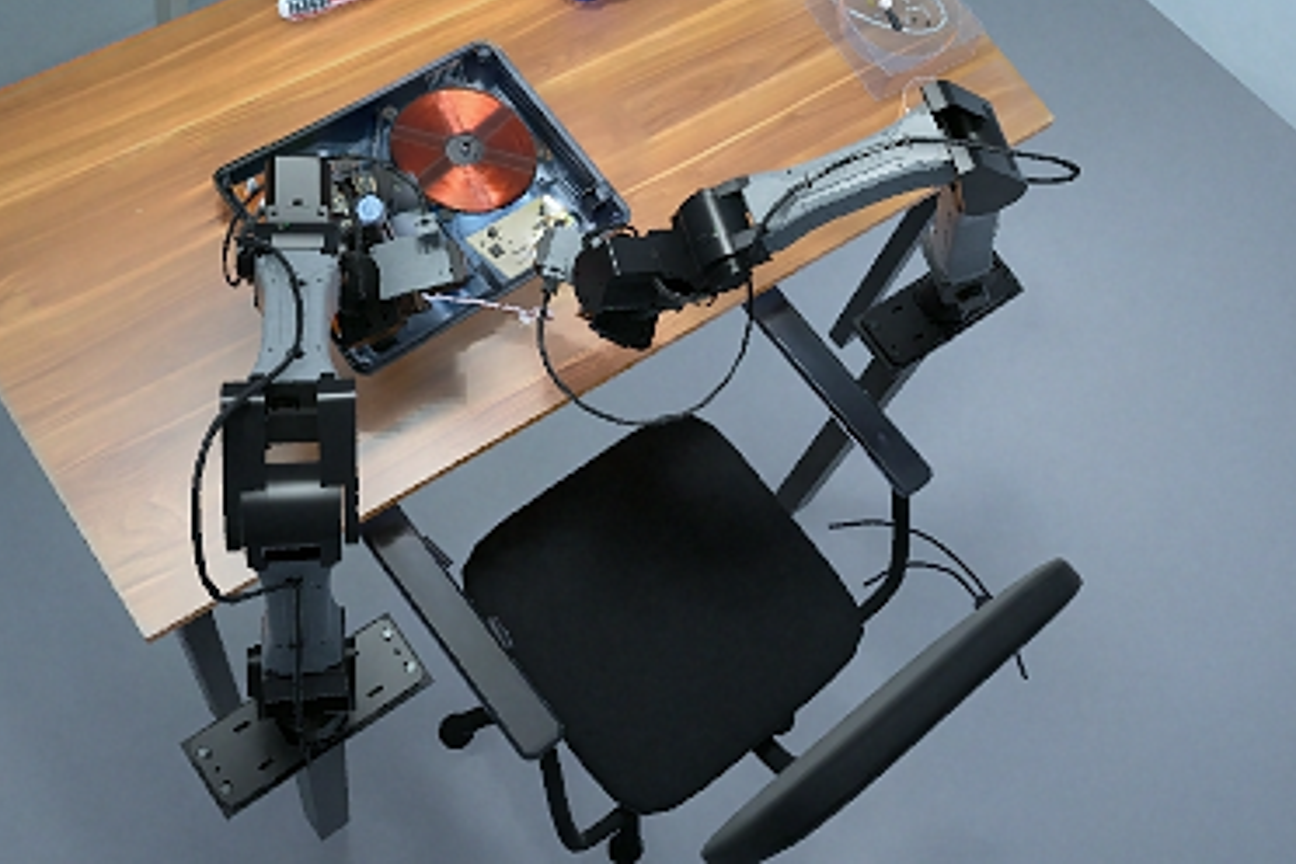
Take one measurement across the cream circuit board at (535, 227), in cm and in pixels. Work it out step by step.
True size ≈ 10.7 cm
Edges: (487, 260), (567, 206)
Size in pixels = √((567 − 487)² + (260 − 206)²) = 97 px
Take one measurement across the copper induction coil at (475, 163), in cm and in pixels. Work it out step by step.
True size ≈ 15.4 cm
Edges: (418, 97), (512, 205)
Size in pixels = √((512 − 418)² + (205 − 97)²) = 143 px
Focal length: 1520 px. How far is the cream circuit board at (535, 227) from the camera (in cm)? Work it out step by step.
Depth = focal length × true size ÷ size in pixels = 1520 × 10.7 ÷ 97 = 167.7 cm
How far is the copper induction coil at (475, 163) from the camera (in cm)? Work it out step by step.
Depth = focal length × true size ÷ size in pixels = 1520 × 15.4 ÷ 143 = 163.7 cm
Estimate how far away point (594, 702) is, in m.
1.75
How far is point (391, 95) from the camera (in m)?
1.64
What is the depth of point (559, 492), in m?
1.85
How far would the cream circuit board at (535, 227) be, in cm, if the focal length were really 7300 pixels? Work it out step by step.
Depth = focal length × true size ÷ size in pixels = 7300 × 10.7 ÷ 97 = 805.3 cm
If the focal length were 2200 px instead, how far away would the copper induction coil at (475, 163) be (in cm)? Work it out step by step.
Depth = focal length × true size ÷ size in pixels = 2200 × 15.4 ÷ 143 = 236.9 cm
